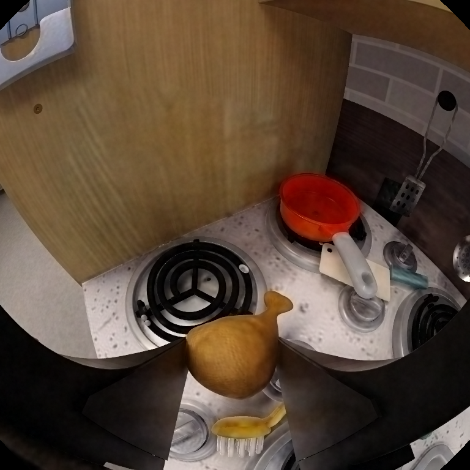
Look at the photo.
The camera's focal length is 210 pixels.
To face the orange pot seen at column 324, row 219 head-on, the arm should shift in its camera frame up.
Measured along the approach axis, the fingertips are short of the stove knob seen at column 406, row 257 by nine centimetres.
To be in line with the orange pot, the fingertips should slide ten centimetres to the right.
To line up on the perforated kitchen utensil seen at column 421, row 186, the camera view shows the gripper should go up.
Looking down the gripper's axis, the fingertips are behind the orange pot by fourteen centimetres.
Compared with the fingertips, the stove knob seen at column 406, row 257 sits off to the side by twenty centimetres to the right.
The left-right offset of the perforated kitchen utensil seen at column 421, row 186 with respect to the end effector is nineteen centimetres to the right.
